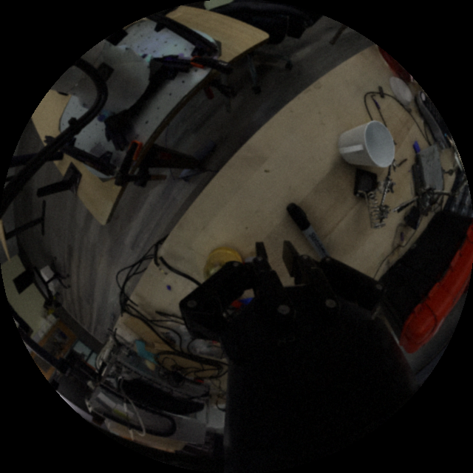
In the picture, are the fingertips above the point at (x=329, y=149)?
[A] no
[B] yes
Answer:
A
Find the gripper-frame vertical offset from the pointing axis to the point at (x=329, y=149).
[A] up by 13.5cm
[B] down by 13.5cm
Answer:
A
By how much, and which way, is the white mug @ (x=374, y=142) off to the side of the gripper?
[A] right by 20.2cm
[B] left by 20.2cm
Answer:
A
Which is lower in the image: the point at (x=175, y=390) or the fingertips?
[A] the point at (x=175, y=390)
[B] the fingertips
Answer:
A
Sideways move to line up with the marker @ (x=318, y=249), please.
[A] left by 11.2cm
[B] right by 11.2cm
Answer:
B
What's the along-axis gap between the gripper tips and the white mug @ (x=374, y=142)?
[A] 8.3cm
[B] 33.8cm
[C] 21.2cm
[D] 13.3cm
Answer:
A
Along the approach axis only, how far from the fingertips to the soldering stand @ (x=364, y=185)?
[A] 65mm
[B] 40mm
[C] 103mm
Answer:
C
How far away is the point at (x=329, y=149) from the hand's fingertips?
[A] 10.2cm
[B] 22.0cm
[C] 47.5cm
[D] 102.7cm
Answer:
B
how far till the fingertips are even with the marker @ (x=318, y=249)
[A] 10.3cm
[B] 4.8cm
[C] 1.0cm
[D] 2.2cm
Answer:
A
